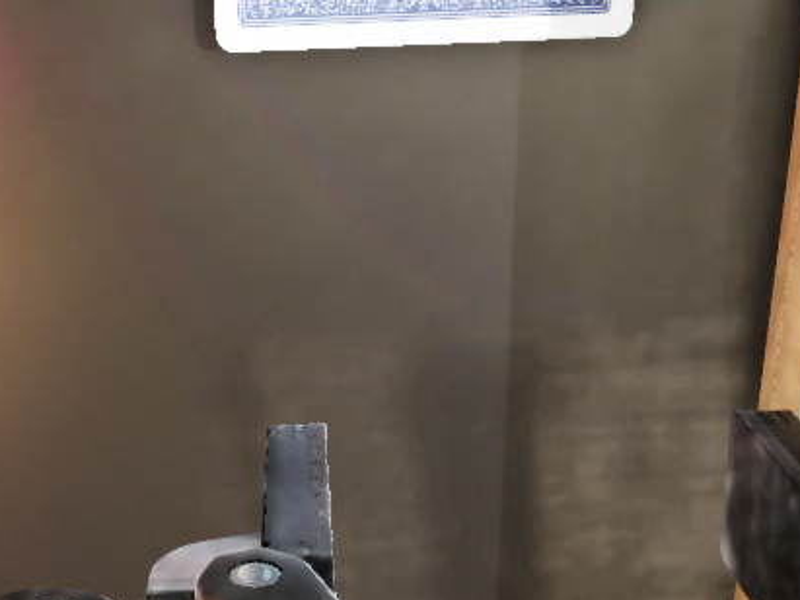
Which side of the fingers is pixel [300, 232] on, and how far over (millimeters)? From here, 28 millimeters left.
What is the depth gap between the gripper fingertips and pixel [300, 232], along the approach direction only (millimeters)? 131 millimeters or so.
